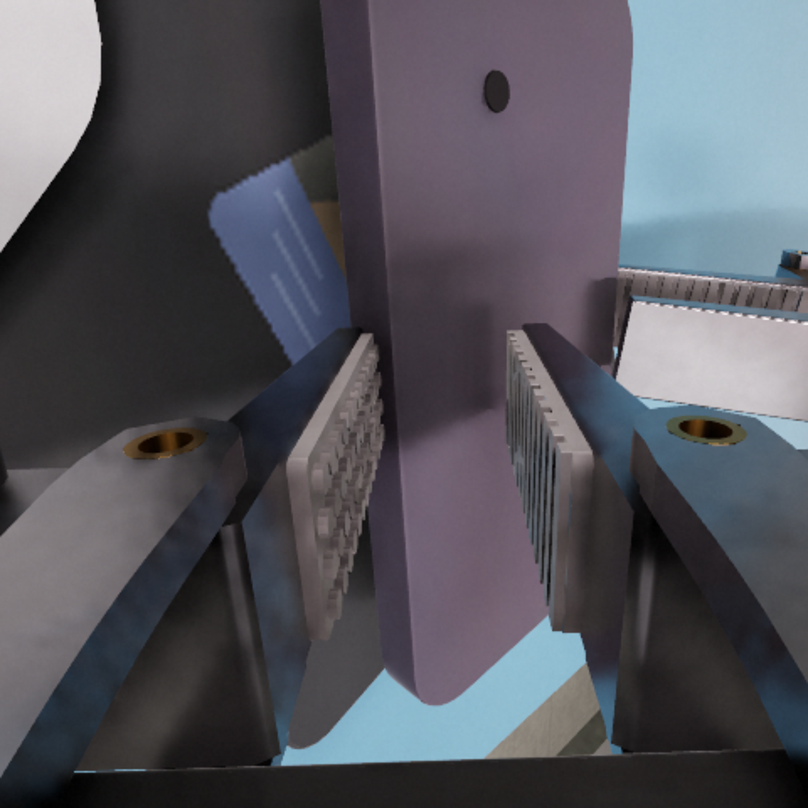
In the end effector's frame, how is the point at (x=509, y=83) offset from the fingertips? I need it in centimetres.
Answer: Shift 1.3 cm to the right, 5.4 cm up and 2.3 cm forward.
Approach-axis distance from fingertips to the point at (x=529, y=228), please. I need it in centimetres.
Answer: 2.8 cm more.
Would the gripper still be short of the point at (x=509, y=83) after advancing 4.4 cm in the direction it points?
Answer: No
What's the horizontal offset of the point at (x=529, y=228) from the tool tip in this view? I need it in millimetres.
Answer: Estimate: 18 mm to the right.
